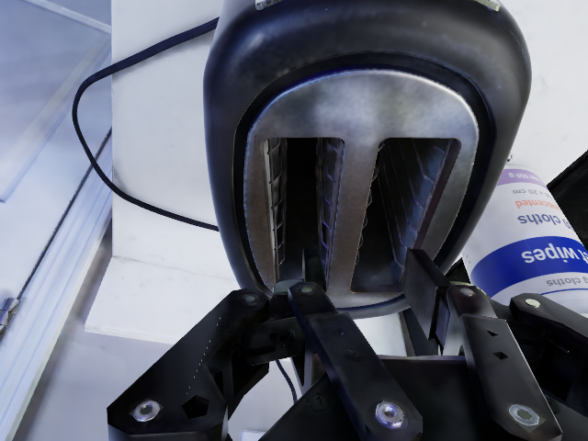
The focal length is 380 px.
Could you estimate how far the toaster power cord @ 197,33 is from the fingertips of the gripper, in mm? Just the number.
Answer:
246
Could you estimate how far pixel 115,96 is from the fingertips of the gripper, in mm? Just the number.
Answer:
313
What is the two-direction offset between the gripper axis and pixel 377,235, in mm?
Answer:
35 right, 30 down
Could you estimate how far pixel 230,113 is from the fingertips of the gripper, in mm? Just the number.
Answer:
89
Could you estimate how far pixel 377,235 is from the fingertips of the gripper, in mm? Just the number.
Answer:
132
